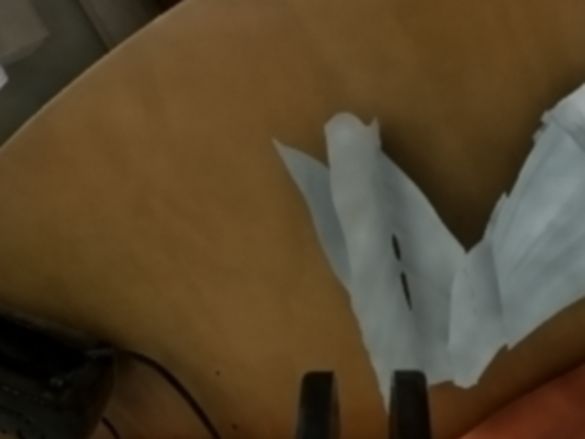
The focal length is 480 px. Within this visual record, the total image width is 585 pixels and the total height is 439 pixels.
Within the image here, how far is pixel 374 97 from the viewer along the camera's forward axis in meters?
0.142

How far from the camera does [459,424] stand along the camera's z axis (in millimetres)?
214

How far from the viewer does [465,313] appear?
5.25 inches

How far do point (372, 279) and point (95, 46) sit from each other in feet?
2.448

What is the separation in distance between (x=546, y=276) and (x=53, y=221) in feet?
0.611

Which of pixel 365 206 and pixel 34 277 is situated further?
pixel 34 277

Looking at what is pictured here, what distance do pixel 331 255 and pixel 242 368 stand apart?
11.8 cm

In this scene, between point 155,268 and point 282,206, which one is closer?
point 282,206

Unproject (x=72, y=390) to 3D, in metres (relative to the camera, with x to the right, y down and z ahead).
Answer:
(-0.098, 0.069, 0.187)

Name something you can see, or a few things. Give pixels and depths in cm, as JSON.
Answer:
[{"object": "white paper wipe", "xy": [478, 309], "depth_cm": 13.4}, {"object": "black electronic gadget", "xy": [46, 370], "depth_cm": 19.0}]

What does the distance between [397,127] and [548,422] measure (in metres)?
0.147

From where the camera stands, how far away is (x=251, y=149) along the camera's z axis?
0.157 m

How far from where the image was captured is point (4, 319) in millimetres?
207

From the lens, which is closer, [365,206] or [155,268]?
[365,206]

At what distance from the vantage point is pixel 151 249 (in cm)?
18.5

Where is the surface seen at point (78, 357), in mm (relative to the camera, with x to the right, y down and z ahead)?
(-100, 58, 202)

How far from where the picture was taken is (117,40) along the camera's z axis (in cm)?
75.0

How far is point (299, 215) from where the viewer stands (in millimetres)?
167
